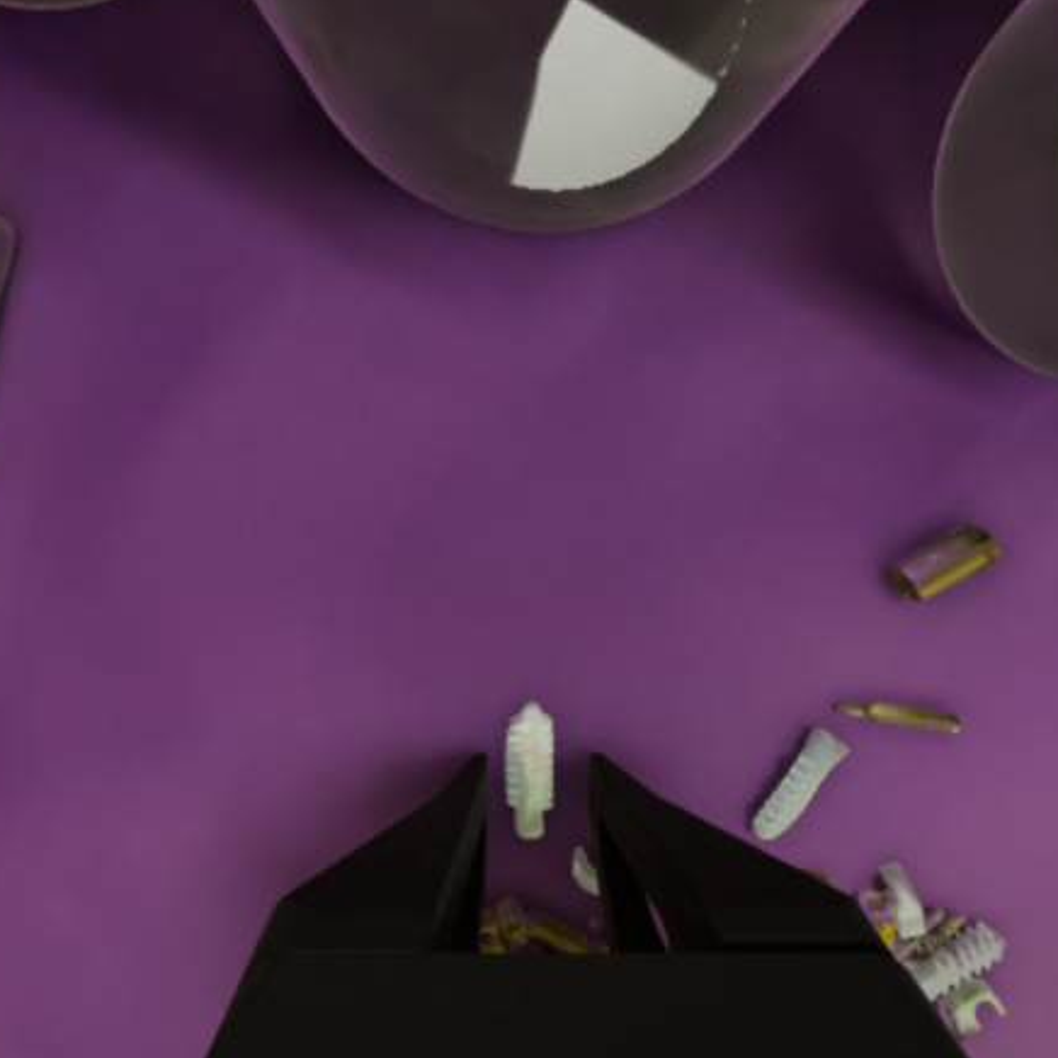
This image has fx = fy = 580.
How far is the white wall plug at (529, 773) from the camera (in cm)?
14.4
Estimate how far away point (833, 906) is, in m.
0.066
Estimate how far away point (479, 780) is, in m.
0.115
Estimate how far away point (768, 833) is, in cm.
14.0
